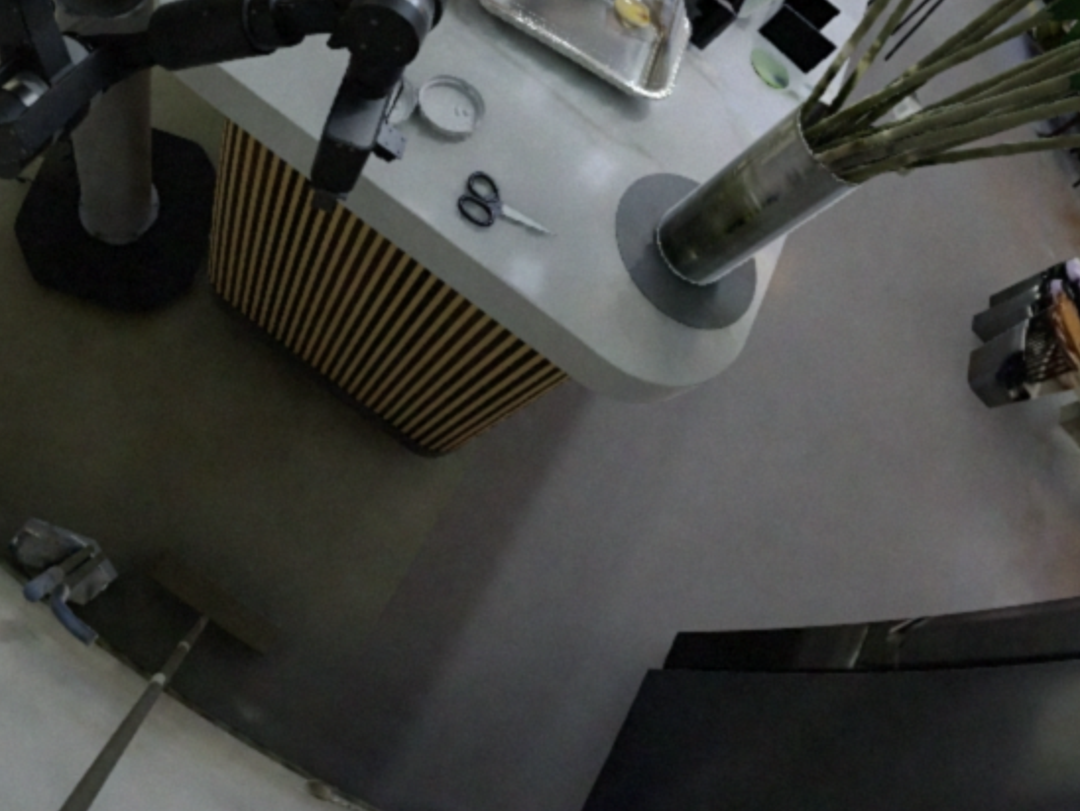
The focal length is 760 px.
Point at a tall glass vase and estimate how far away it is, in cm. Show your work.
Location: (722, 207)
Endpoints: (731, 159), (783, 236)
Size in the image = √((783 - 731)² + (236 - 159)²) = 93 px
True size ≈ 11.6 cm
Distance = focal length × true size / size in the image = 760 × 11.6 / 93 = 94.8 cm
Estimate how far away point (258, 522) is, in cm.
161.6
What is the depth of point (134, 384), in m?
1.578
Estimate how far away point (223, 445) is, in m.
1.636
